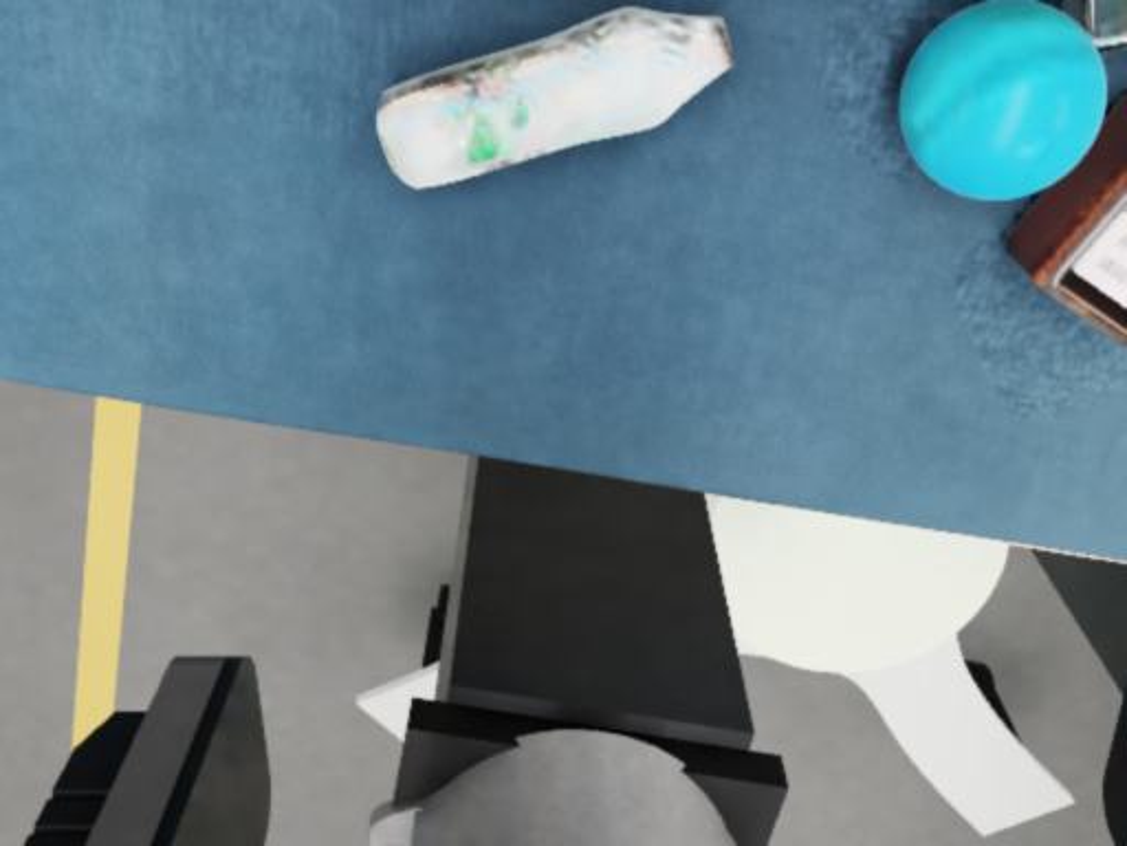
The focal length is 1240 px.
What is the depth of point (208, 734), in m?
0.106
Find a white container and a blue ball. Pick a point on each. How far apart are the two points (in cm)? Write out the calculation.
White container: at (414, 120), depth ~ 40.6 cm
Blue ball: at (1009, 126), depth ~ 37.4 cm
Gap in the image plane ~ 18.4 cm
Depth gap = 40.6 - 37.4 = 3.2 cm
Distance = sqrt(gap in the image plane**2 + depth gap**2) = sqrt(18.4**2 + 3.2**2) = 18.7 cm
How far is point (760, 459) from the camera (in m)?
0.496
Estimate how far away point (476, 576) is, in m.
0.628
